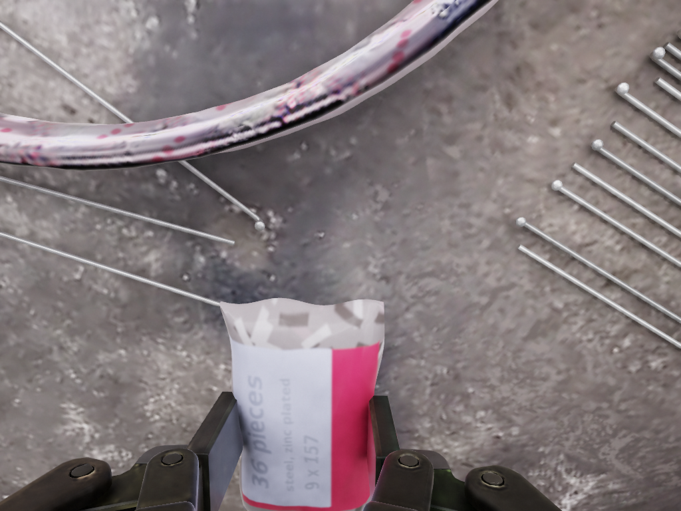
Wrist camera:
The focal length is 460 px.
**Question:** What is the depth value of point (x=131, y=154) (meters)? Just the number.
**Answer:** 0.171

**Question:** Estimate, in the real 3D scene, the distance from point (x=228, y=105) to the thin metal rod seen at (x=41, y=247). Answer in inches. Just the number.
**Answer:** 5.5

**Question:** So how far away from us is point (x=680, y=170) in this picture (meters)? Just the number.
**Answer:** 0.219

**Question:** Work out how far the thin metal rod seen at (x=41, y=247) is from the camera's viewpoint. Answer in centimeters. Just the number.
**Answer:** 24.1

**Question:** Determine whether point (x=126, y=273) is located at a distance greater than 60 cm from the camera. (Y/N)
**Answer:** N

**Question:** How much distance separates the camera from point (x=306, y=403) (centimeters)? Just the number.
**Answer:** 14.1

